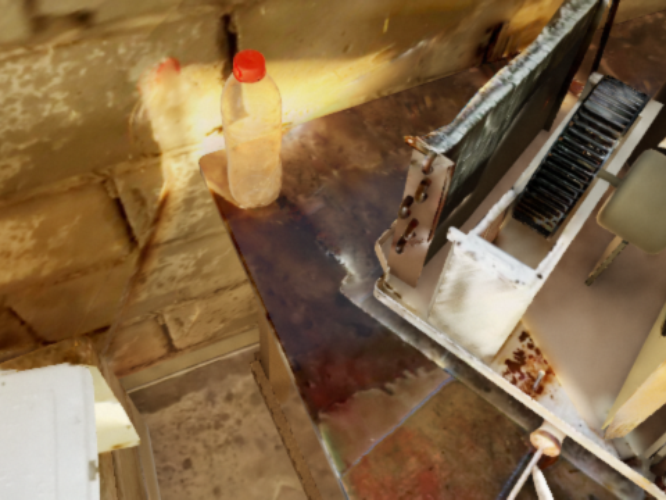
Tell me how far it is between the plastic bottle located at [255, 129] and the dirty appliance located at [652, 321]. Answer in millimeters. Answer in a sentence. -> It's about 477 millimetres.
Tell me how far it is between the spot at pixel [534, 193] and the spot at pixel [397, 309]. Answer in millimeters. Answer in a sentence. -> It's about 180 millimetres.
Tell me how far it is between the spot at pixel [525, 324] and the spot at pixel [430, 160]. Answer in millimeters. Answer in a sentence. -> It's about 250 millimetres.
Tell me how far it is between the spot at pixel [120, 436] and the spot at pixel [586, 264]. Answer in millimeters. Answer in a sentence. -> It's about 612 millimetres.
Tell which is farther away: the plastic bottle located at [255, 129] or the spot at pixel [430, 160]. Answer in a sentence. -> The plastic bottle located at [255, 129] is further away.
Find the depth of the dirty appliance located at [652, 321]. Answer in millimeters. Answer in a sentence. -> The depth is 688 millimetres.
closer one? the spot at pixel [120, 436] / the spot at pixel [618, 96]
Answer in a sentence. -> The spot at pixel [618, 96] is closest.
